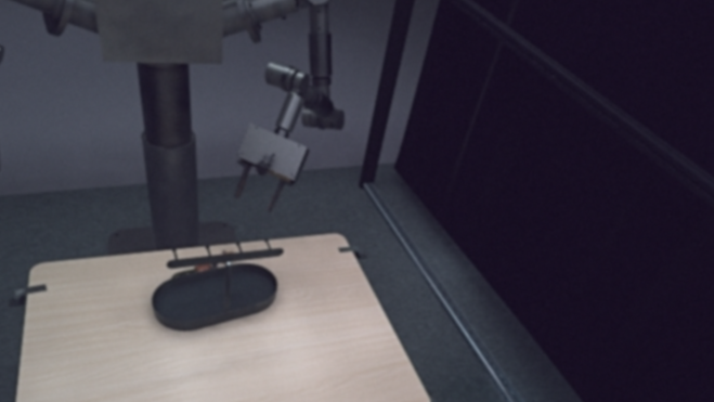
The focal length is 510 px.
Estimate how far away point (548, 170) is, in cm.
195.3
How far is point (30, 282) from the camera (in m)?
1.174
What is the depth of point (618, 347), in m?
1.782
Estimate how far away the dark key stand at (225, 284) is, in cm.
119.8
